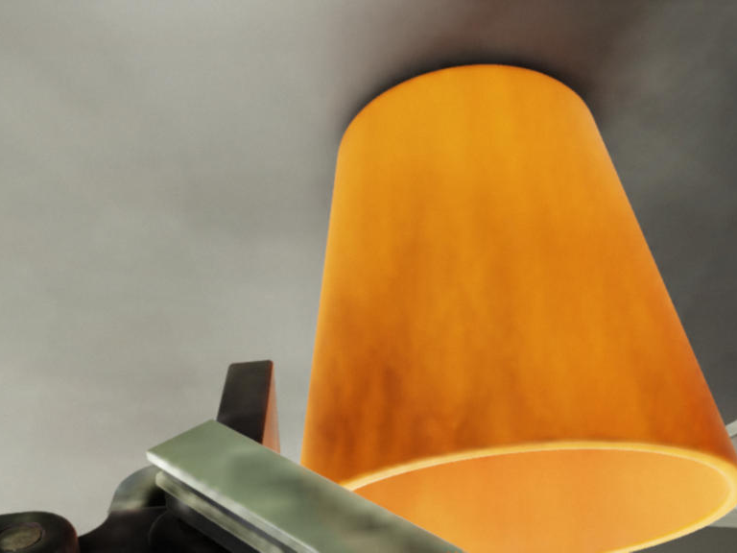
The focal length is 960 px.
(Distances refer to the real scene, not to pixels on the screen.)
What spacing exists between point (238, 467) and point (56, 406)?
0.237 metres

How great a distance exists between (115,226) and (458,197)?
100 millimetres

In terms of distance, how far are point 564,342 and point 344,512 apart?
62 mm

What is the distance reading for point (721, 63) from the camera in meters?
0.192

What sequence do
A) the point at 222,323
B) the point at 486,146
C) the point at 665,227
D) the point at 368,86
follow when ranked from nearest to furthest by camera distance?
the point at 486,146
the point at 368,86
the point at 665,227
the point at 222,323

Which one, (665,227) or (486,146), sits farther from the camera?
(665,227)

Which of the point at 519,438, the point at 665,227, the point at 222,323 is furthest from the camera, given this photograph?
the point at 222,323

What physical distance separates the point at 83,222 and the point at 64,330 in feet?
0.191

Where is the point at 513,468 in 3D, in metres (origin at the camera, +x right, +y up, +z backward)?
(0.031, -0.042, -0.207)

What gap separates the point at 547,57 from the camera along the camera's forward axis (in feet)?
0.615

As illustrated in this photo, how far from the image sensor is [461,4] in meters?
0.174

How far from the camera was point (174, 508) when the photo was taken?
0.108 metres

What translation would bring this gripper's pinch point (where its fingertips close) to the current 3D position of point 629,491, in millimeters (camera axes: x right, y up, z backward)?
(26, -26, -20)

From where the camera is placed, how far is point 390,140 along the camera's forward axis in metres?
0.180

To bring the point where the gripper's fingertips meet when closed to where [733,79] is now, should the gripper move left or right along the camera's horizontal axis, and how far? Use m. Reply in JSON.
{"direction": "right", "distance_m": 0.048}

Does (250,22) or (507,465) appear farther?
(507,465)

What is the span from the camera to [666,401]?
14.4 centimetres

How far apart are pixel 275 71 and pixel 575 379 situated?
0.086m

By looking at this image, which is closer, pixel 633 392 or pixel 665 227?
pixel 633 392

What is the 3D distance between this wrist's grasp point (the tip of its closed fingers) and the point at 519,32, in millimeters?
63

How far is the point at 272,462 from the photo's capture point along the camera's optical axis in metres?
0.103

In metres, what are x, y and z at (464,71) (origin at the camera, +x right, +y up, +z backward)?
(0.018, 0.039, -0.184)

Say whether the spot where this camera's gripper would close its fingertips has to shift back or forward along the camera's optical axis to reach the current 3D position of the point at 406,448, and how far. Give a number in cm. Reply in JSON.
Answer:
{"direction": "back", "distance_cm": 3.3}

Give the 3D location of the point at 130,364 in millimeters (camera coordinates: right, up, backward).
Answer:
(-73, -27, -296)

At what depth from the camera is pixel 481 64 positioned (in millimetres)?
185

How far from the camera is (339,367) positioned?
160 mm

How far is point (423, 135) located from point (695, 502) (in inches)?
3.32
